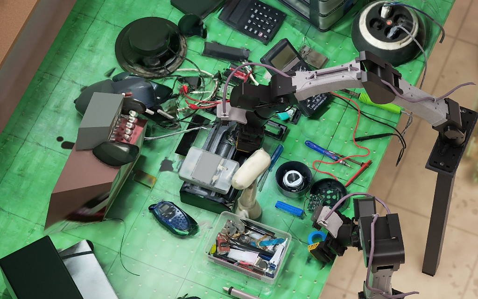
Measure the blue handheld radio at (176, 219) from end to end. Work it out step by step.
Physical size ≈ 14.0 cm
Edges: (155, 203), (195, 235)
Size in pixels = √((195 - 155)² + (235 - 203)²) = 51 px
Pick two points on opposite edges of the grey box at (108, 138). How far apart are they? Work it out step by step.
Physical size ≈ 18.7 cm
Edges: (104, 163), (116, 94)
Size in pixels = √((116 - 104)² + (163 - 94)²) = 70 px
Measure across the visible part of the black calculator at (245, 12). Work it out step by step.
Physical size ≈ 16.9 cm
Edges: (225, 1), (277, 30)
Size in pixels = √((277 - 225)² + (30 - 1)²) = 60 px
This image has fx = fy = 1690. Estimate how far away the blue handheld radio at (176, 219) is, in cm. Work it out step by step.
Distance from the camera = focal length × physical size / size in pixels = 1690 × 14.0 / 51 = 463.9 cm
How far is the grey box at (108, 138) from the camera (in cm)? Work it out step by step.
Distance from the camera = focal length × physical size / size in pixels = 1690 × 18.7 / 70 = 451.5 cm
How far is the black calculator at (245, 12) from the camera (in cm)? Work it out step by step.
Distance from the camera = focal length × physical size / size in pixels = 1690 × 16.9 / 60 = 476.0 cm
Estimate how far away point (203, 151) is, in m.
4.447
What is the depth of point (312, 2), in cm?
466.6
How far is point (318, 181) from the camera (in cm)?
449.3
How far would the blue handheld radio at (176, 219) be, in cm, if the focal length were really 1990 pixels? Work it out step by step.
Distance from the camera = focal length × physical size / size in pixels = 1990 × 14.0 / 51 = 546.3 cm
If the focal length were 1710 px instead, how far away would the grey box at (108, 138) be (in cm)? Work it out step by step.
Distance from the camera = focal length × physical size / size in pixels = 1710 × 18.7 / 70 = 456.8 cm
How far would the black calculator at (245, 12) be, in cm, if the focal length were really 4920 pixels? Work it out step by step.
Distance from the camera = focal length × physical size / size in pixels = 4920 × 16.9 / 60 = 1385.8 cm
